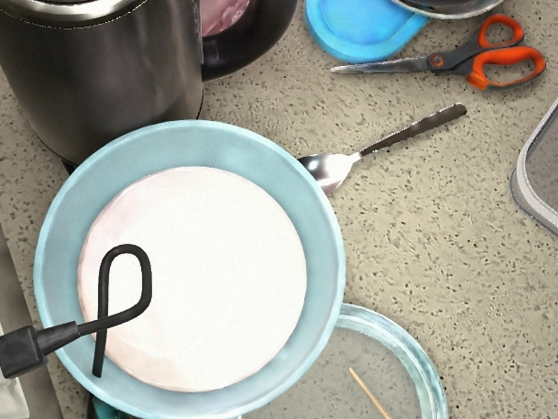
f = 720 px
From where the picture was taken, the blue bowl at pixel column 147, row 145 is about fifty-four centimetres away.
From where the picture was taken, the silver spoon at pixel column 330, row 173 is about sixty-four centimetres away.
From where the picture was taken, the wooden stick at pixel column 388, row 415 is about fifty-seven centimetres away.
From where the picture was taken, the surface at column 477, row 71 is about sixty-seven centimetres away.
